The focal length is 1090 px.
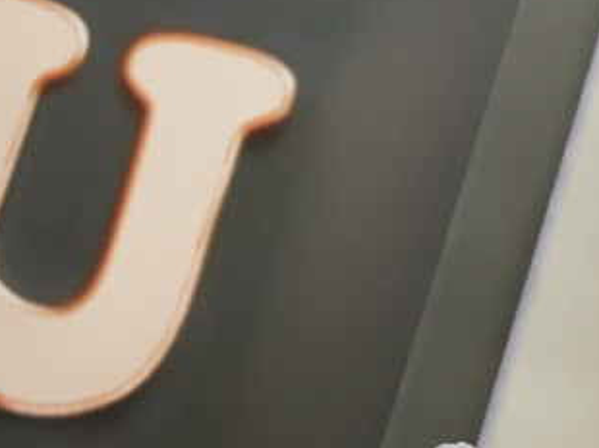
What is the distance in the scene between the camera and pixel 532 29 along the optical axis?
200 mm

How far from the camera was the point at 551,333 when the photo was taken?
0.616 feet

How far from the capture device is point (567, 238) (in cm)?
19.1

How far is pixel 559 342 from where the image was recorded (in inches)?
7.36

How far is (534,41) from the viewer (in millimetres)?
199

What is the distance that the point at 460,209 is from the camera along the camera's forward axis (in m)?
0.20

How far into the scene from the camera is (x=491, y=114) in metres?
0.20
